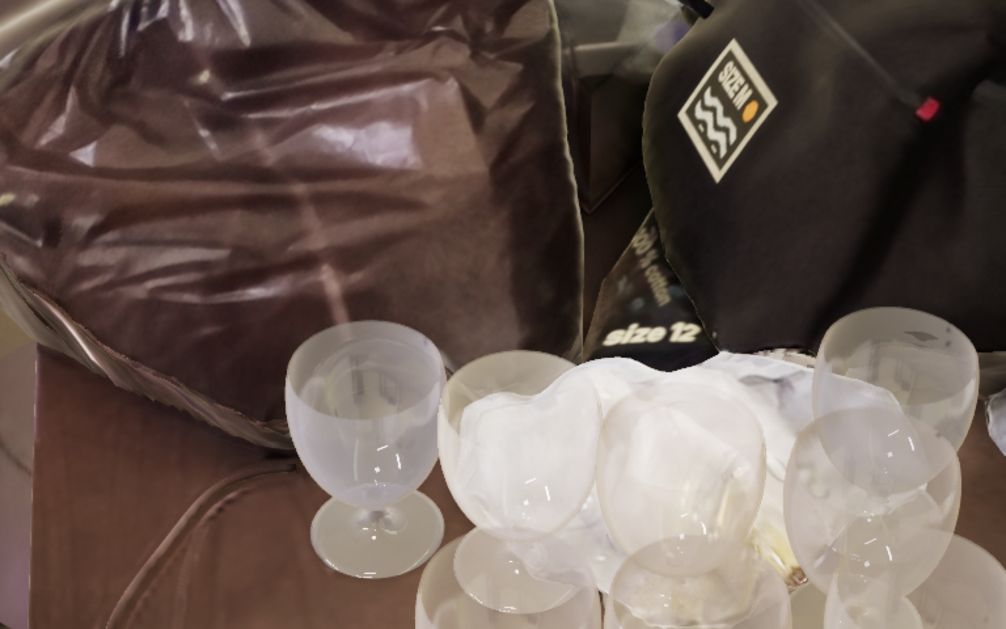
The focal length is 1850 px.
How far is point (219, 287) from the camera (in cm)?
90.3
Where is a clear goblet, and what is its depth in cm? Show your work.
Position in the image: (354, 425)
Opposite edges: (366, 319), (366, 577)
Span in the image = 577 - 319 = 258 px
Actual span ~ 12.6 cm
Depth = focal length * actual span / span in the image = 1850 * 12.6 / 258 = 90.3 cm
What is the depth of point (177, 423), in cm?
99.1
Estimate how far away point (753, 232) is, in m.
0.97
